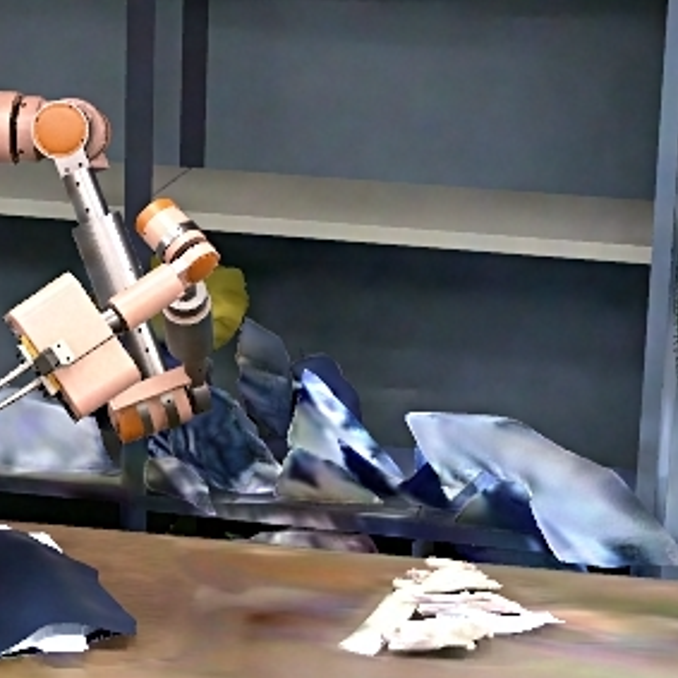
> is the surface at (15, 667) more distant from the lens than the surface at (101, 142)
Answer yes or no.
No
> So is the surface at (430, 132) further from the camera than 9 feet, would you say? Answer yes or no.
Yes
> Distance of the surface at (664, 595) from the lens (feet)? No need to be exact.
9 feet
